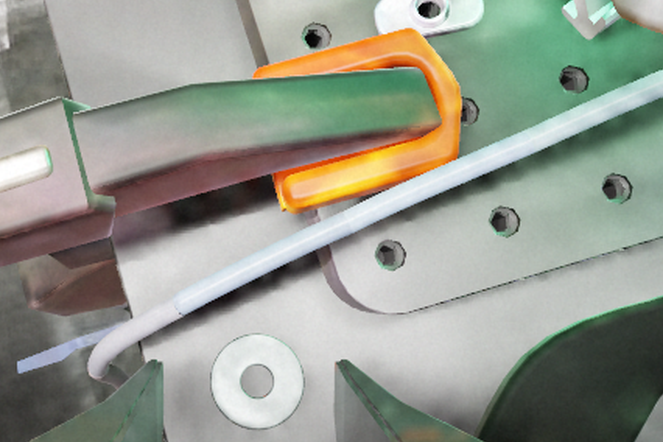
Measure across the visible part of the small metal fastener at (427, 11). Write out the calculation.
Real span ≈ 2.4 cm
Opposite edges: (375, 23), (482, 0)
Span in pixels = √((482 - 375)² + (23 - 0)²) = 109 px
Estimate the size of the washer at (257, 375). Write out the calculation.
Real span ≈ 2.0 cm
Opposite edges: (257, 333), (257, 429)
Span in pixels = 429 - 333 = 96 px
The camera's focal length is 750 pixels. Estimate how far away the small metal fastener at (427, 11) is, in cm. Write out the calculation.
Distance from the camera = focal length × real span / span in pixels = 750 × 2.4 / 109 = 16.5 cm
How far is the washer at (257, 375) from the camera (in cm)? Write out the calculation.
Distance from the camera = focal length × real span / span in pixels = 750 × 2.0 / 96 = 15.6 cm
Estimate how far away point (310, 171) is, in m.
0.149
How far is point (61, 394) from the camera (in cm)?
99.3
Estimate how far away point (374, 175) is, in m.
0.149
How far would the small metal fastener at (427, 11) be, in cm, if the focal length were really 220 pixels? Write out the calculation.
Distance from the camera = focal length × real span / span in pixels = 220 × 2.4 / 109 = 4.8 cm
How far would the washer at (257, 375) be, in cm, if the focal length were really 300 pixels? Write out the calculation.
Distance from the camera = focal length × real span / span in pixels = 300 × 2.0 / 96 = 6.2 cm
